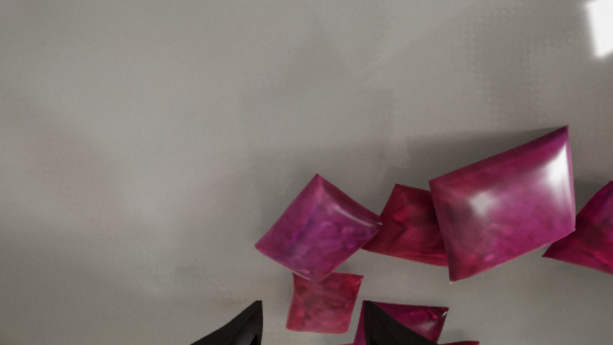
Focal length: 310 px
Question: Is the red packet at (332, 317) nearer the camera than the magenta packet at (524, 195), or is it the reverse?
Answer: magenta packet

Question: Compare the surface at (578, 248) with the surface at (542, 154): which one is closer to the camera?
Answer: surface at (542, 154)

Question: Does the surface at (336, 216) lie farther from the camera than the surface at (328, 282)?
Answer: no

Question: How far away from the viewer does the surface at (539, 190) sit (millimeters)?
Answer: 106

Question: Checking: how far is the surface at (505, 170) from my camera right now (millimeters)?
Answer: 102

